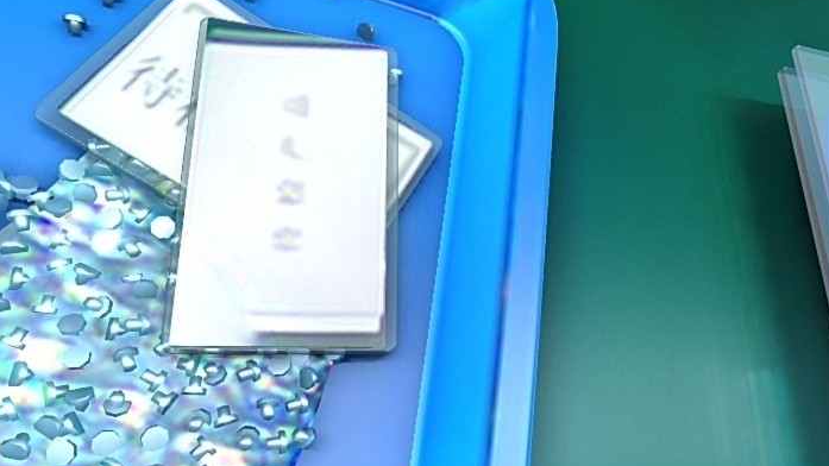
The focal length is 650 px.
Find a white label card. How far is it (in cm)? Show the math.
Location: (301, 180)
Edge pixels: (179, 185), (398, 188)
Apparent size = sqrt((398 - 179)^2 + (188 - 185)^2) = 219 px
Real size ≈ 5.9 cm
Distance from the camera = focal length * real size / apparent size = 650 * 5.9 / 219 = 17.5 cm
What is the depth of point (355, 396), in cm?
18.2
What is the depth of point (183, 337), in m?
0.162
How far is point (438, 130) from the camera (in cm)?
22.2
